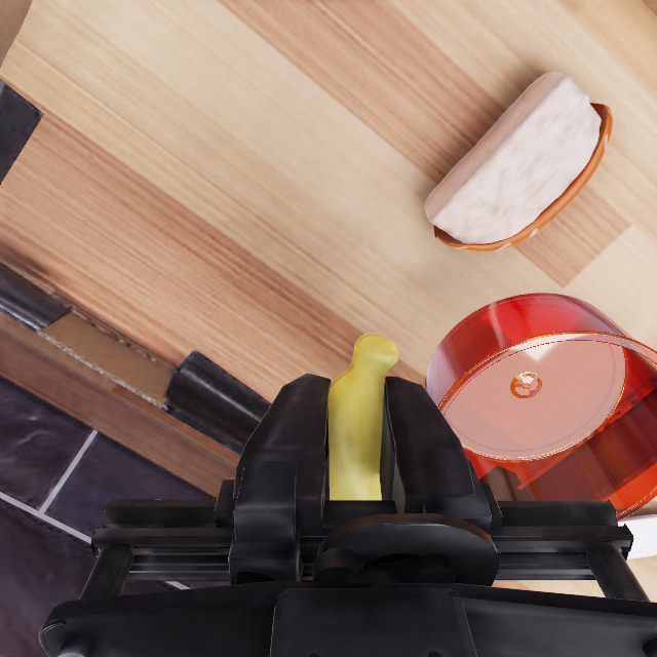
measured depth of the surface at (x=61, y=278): 8 inches.
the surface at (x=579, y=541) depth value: 4 inches.
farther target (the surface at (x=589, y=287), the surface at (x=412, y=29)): The surface at (x=589, y=287).
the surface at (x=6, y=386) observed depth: 9 inches.
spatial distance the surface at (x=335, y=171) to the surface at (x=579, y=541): 5 inches.
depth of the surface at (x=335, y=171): 7 inches.
